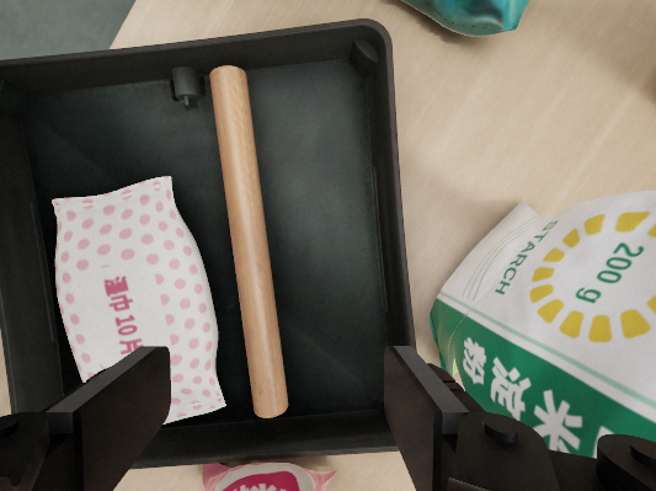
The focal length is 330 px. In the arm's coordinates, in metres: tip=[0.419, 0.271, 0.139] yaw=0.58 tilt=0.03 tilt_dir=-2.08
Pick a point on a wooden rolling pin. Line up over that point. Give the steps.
Wooden rolling pin: pixel (234, 164)
Going straight down, the gripper lands at: (302, 283)
Offset right in the picture ≈ -0.043 m
Offset up in the picture ≈ 0.084 m
Picture right, in the arm's axes = (cos(yaw), sin(yaw)) = (cos(0.58), sin(0.58)) = (0.836, 0.548)
Picture up, in the arm's axes = (-sin(yaw), cos(yaw)) = (-0.548, 0.836)
Move = offset right * picture right + offset up * picture up = -0.043 * (0.836, 0.548) + 0.084 * (-0.548, 0.836) = (-0.082, 0.047) m
New position = tip + move = (0.419, 0.271) + (-0.082, 0.047) = (0.337, 0.318) m
Distance to move = sqrt((-0.082)^2 + 0.047^2) = 0.095 m
Lined up to begin with (within 0.02 m)? 0.095 >= 0.02, so no
